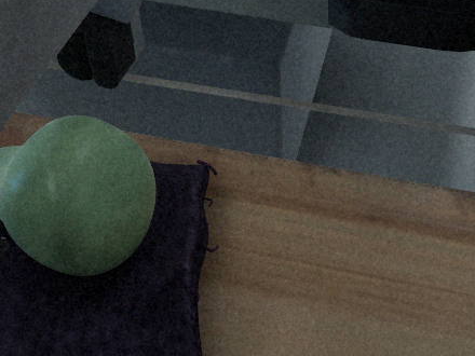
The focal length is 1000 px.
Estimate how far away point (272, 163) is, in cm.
30.2
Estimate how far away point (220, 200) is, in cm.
29.4
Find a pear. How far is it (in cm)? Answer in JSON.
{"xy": [54, 192], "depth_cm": 23.4}
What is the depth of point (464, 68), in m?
0.758
